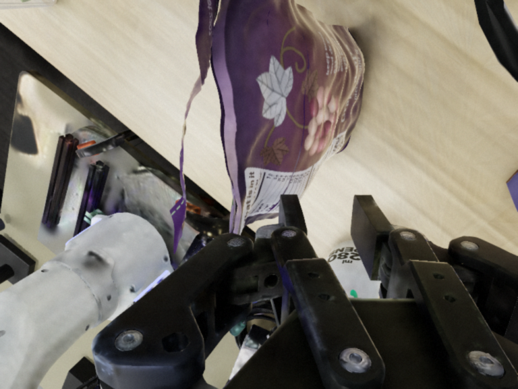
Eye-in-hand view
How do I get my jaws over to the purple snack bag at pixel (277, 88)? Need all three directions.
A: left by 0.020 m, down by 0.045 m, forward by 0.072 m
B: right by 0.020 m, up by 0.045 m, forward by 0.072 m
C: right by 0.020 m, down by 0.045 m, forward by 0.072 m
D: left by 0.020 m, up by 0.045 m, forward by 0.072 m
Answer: D
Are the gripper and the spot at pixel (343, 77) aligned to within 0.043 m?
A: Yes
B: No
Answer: B
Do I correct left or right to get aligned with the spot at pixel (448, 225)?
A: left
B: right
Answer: B
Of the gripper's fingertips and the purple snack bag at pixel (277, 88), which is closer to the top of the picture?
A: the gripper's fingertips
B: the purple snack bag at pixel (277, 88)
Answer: B
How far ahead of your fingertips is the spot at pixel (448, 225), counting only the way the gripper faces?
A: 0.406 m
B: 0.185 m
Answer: B
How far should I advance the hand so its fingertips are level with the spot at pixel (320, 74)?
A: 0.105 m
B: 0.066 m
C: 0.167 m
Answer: A
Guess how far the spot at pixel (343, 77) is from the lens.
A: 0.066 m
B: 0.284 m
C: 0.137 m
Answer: B
